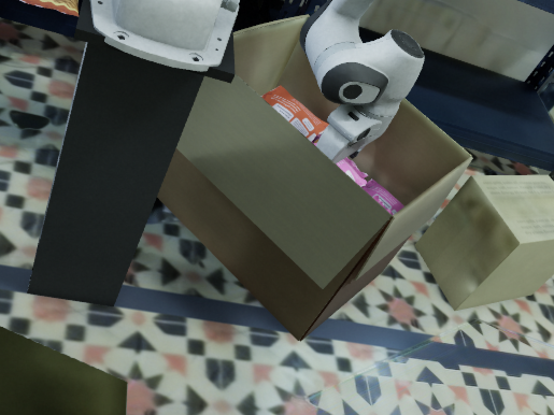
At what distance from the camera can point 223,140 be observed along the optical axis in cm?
111.5

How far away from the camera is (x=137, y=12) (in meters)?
0.708

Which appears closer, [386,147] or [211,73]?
[211,73]

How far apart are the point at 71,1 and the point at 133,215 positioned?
2.068ft

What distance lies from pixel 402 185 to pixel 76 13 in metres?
0.752

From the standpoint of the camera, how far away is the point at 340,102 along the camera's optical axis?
3.696 ft

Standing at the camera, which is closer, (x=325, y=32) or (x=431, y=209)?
(x=325, y=32)

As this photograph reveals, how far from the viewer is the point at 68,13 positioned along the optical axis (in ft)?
4.597

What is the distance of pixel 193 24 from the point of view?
2.369 feet

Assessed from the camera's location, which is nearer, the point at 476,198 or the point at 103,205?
the point at 103,205

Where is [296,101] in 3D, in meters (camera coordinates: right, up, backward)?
(0.040, 0.218, -1.408)

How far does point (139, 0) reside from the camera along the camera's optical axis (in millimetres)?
702

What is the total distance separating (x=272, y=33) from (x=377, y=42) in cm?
27.5

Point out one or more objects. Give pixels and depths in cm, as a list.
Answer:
- small brown box (533, 235): 137.3 cm

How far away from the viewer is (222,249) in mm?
1320

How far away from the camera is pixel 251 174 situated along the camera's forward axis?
109.6 cm

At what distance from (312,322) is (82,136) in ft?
1.810

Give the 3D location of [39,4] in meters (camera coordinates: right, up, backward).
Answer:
(-0.476, 0.407, -1.387)
